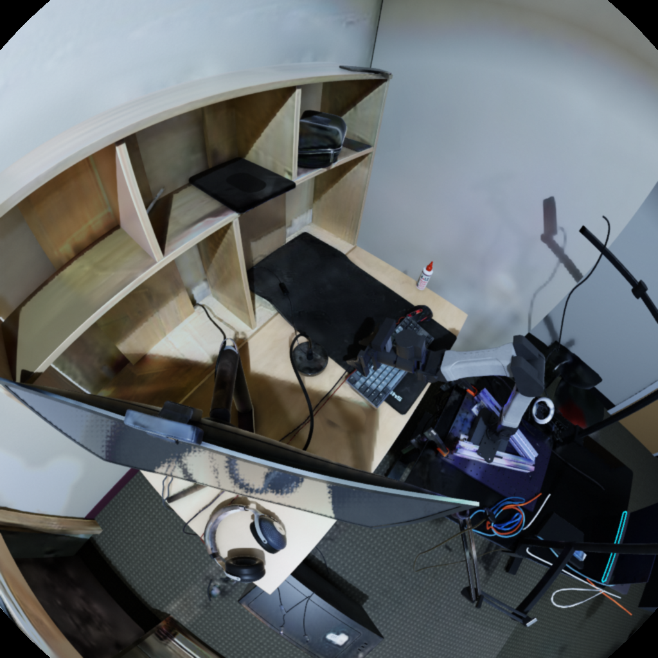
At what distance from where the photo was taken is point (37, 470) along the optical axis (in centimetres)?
64.6

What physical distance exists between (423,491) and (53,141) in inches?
31.68

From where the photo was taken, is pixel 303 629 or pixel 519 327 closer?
pixel 303 629

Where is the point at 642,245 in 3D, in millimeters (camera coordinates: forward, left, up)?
(989, -1846, 493)

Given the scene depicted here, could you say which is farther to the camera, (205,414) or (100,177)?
(205,414)

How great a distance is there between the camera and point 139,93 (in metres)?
0.422

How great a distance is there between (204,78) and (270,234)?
68.0cm

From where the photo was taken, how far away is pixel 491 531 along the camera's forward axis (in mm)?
706

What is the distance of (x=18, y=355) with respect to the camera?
13.76 inches

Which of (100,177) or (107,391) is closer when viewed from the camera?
(100,177)

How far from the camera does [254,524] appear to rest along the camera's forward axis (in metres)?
0.614

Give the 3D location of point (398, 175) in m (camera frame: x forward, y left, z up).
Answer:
(1.265, -0.333, 0.733)

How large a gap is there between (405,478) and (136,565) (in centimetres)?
159.4

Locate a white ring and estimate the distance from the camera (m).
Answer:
[537, 411], 0.908 m

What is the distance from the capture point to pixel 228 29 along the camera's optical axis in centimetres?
44.9

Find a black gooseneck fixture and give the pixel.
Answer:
[316,360]

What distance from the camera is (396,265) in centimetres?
166.2

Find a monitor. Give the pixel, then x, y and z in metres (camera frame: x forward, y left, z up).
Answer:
[98,428], at (0.348, 0.359, -0.155)

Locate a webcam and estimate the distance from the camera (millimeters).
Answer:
(177, 419), 300 millimeters

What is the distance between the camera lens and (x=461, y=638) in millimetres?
893

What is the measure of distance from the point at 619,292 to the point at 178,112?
2.324 metres
